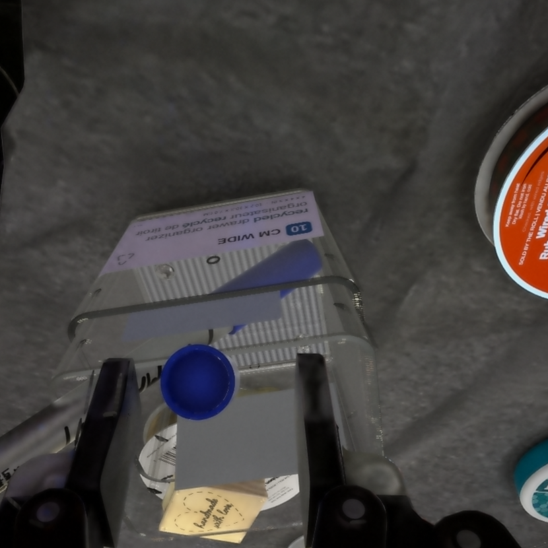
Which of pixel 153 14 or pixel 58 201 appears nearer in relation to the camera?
pixel 153 14

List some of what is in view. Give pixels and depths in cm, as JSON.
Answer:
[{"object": "clear box", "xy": [229, 238], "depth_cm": 22.6}]

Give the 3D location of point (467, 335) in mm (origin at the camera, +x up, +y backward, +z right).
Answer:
(-32, -317, 101)

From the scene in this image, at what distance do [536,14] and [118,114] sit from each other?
158 mm

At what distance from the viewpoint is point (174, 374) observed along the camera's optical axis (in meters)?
0.131

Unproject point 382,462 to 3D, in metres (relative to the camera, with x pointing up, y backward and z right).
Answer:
(-0.038, -0.122, 0.022)

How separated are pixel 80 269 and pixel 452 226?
0.174 m

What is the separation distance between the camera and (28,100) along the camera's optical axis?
229 millimetres

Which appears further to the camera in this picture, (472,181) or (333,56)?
(472,181)

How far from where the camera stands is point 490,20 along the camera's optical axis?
8.48 inches

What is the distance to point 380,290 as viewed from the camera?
0.970 ft

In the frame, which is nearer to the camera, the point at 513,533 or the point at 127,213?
the point at 127,213

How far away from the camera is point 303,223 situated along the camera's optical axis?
0.741 ft

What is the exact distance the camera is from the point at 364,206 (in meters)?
0.265

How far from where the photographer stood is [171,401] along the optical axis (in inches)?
4.92

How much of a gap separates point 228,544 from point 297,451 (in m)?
0.339

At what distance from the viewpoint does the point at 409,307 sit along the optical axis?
0.999 feet

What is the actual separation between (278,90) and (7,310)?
0.573 feet
